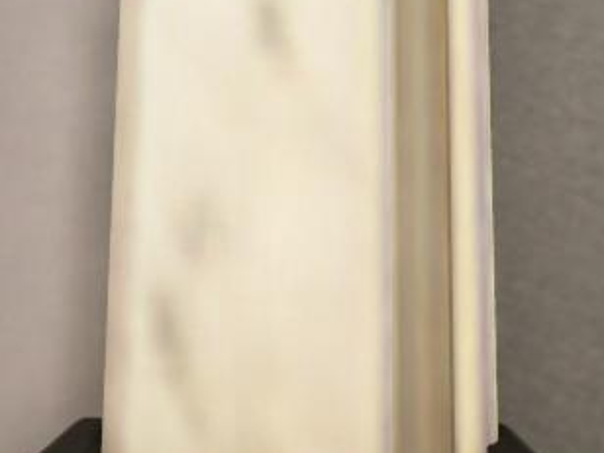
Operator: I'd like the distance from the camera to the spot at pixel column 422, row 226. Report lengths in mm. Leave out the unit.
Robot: 114
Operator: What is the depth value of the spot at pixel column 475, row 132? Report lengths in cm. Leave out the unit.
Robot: 11.0
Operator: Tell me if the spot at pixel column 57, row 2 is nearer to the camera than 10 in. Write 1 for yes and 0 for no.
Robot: 1
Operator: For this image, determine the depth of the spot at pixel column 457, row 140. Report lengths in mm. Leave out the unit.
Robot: 110
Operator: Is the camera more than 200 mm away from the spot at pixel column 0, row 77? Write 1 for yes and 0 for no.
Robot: 0
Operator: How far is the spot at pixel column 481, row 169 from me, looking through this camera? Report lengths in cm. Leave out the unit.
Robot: 10.9
